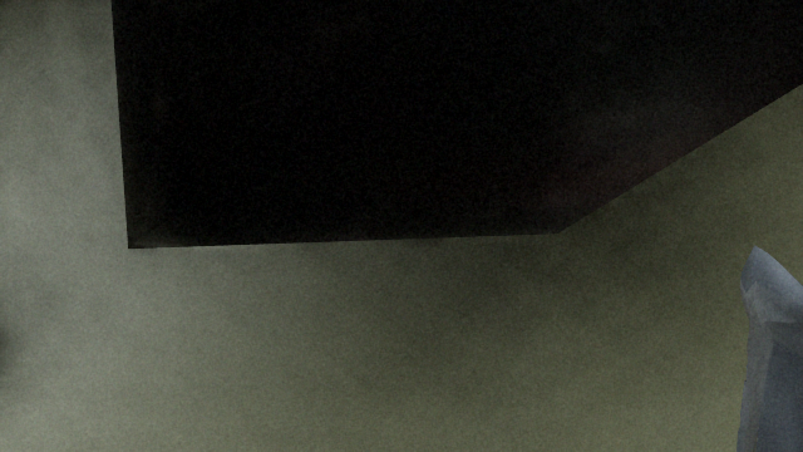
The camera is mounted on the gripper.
Q1. What is the lateral distance, with direction, from the gripper tips to the spot at (x=242, y=323)?
(a) 29 mm to the left (b) 29 mm to the right
A1. a

Q2. the move, not forward, that aims the claw at the spot at (x=543, y=197)?
(a) 25 mm to the right, then 14 mm up (b) 25 mm to the left, then 14 mm up
A2. a

Q3. Verify: TCP axis passes within 50 mm of the spot at (x=285, y=308).
(a) Yes (b) No
A3. a

